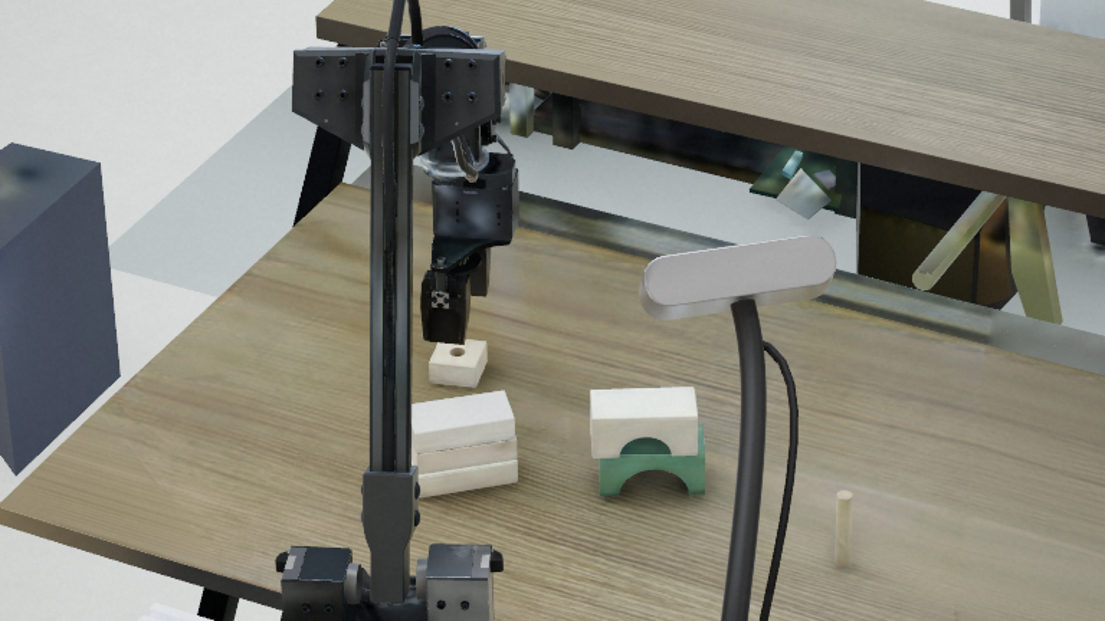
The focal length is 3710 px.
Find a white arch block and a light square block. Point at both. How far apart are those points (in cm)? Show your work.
White arch block: pixel (656, 406), depth ~ 212.9 cm
Light square block: pixel (451, 370), depth ~ 224.7 cm
Offset across the image ~ 12.3 cm
Depth offset = 224.7 - 212.9 = 11.8 cm
Distance = sqrt(offset across the image**2 + depth offset**2) = sqrt(12.3**2 + 11.8**2) = 17.0 cm
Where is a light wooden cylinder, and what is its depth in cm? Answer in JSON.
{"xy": [843, 508], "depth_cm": 206.9}
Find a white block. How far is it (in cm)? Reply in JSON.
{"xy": [446, 420], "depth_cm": 214.3}
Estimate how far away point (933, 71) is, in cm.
229.7
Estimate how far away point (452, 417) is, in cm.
214.5
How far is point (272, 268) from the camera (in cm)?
236.9
